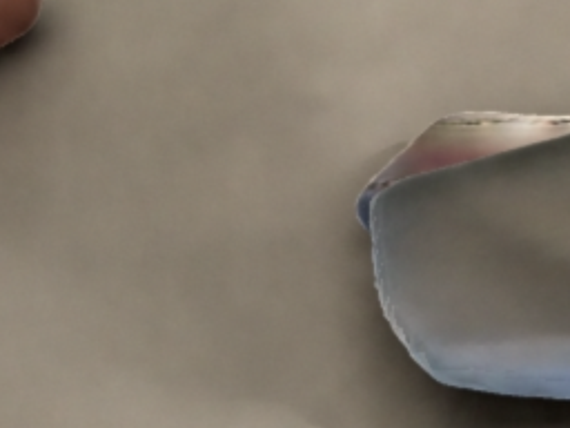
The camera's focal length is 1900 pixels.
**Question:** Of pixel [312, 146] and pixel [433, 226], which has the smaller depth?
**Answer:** Pixel [433, 226].

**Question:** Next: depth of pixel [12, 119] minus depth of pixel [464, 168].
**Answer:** 7.8 centimetres.

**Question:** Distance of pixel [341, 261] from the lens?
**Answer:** 35.9 centimetres.

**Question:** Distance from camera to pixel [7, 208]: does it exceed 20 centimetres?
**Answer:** Yes.

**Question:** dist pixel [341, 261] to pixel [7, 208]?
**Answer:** 7.7 centimetres.

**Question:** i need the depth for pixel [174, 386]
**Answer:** 33.2 centimetres.

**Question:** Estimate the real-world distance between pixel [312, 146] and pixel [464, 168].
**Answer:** 5.6 centimetres.

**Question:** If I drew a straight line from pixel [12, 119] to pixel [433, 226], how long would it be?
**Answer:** 13.0 centimetres.

